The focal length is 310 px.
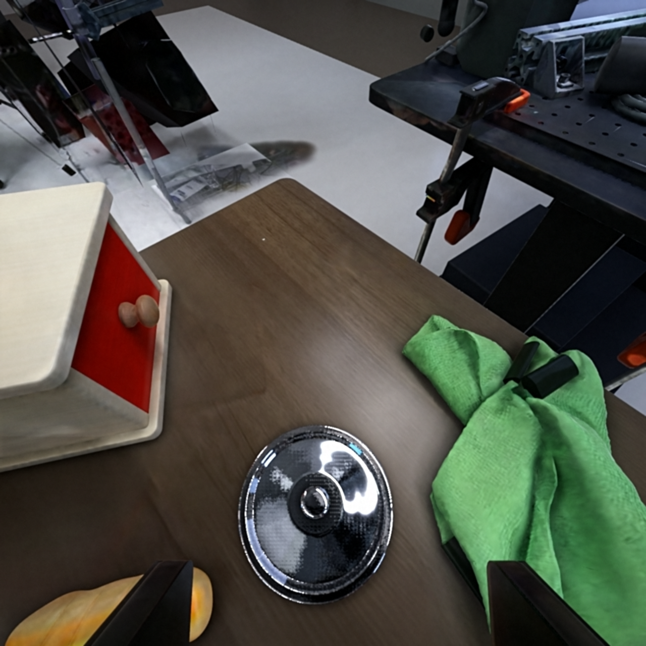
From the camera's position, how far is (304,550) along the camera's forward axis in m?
0.187

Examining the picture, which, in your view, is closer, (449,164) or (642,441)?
(642,441)

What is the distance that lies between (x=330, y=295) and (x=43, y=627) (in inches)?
10.54

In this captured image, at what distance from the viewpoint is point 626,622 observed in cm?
14.4

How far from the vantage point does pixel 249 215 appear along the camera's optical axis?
359mm

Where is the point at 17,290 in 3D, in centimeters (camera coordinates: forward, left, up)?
(15.9, 15.6, 1.6)

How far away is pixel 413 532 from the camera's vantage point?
0.630 ft

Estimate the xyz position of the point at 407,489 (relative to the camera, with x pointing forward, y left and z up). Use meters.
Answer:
(0.205, -0.056, -0.109)

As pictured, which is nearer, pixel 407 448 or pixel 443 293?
pixel 407 448

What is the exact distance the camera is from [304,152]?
1771 mm

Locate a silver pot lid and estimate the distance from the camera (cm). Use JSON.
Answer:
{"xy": [323, 497], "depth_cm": 19.1}

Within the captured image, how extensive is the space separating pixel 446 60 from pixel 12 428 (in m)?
0.580

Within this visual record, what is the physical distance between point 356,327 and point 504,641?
22.1 centimetres

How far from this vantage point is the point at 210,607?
16.7 cm

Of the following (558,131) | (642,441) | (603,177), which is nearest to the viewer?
(642,441)

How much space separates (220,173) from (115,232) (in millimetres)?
1668

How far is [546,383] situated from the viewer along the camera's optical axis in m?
0.205

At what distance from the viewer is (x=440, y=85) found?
385 mm
